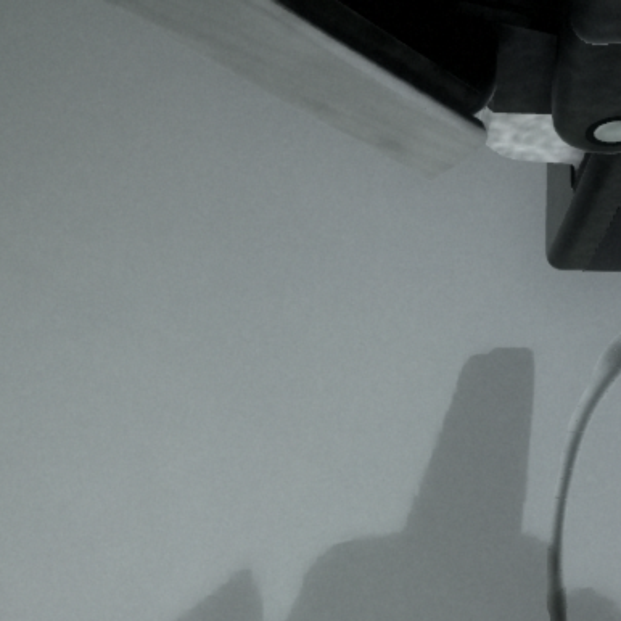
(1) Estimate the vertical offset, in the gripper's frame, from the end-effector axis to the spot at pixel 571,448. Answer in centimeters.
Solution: 2.4 down
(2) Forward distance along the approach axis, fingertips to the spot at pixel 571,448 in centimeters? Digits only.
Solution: 3.3
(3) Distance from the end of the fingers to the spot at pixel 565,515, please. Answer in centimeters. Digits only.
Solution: 4.9
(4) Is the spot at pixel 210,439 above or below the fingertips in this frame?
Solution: Below
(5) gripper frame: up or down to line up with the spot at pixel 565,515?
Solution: down
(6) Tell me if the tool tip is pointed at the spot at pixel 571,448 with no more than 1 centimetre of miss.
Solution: Nope
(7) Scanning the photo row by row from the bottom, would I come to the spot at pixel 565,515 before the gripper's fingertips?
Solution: Yep
